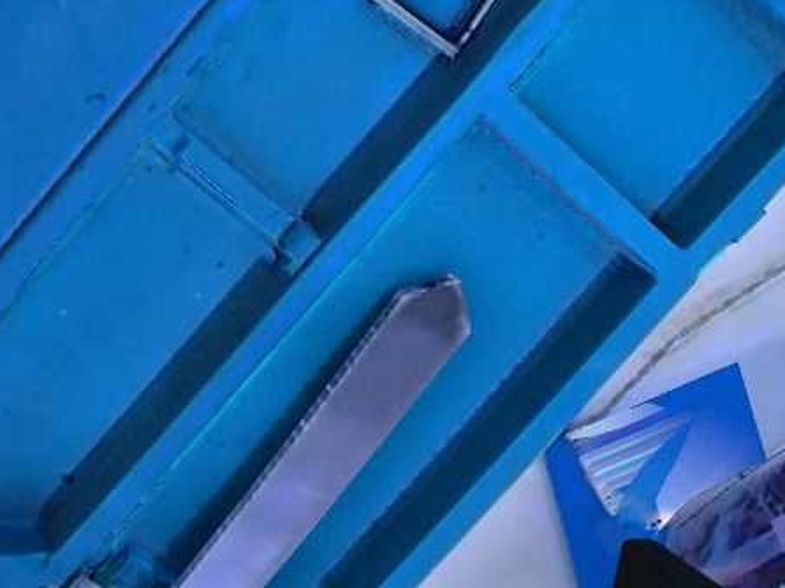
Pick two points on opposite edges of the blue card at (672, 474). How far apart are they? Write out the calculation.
True size: about 3.9 cm
Endpoints: (560, 522), (760, 438)
Apparent size = sqrt((760 - 560)^2 + (522 - 438)^2) = 217 px
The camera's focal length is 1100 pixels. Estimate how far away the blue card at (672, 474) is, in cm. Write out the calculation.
Depth = focal length * true size / apparent size = 1100 * 3.9 / 217 = 19.8 cm
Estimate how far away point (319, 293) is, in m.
0.165
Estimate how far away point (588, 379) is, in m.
0.175
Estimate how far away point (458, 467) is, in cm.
18.3
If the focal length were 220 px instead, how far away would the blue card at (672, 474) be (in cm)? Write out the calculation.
Depth = focal length * true size / apparent size = 220 * 3.9 / 217 = 4.0 cm
